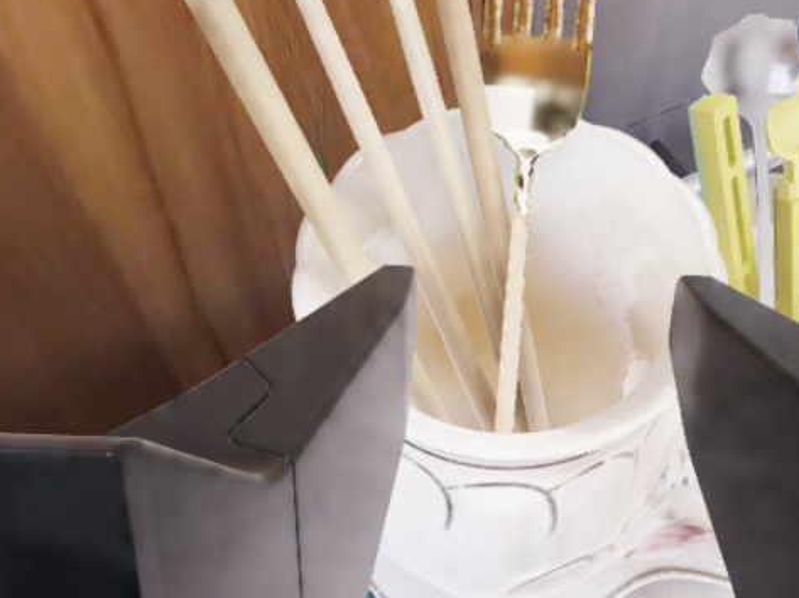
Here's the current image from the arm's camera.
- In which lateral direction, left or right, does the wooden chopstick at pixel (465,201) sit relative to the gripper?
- Left!
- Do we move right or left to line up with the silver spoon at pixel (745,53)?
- right
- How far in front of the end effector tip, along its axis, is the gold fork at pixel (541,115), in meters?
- 0.105m along the approach axis.
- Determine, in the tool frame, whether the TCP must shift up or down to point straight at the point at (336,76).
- In the gripper's frame, the vertical direction toward the point at (336,76) is up.
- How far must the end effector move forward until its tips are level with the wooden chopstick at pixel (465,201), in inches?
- 4.1in more.
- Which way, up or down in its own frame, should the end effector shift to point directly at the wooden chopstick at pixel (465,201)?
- The gripper should go down.
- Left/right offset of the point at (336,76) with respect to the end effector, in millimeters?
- That's 39mm to the left.
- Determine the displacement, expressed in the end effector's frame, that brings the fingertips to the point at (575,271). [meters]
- It's 0.020m to the right, 0.062m down and 0.136m forward in the gripper's frame.
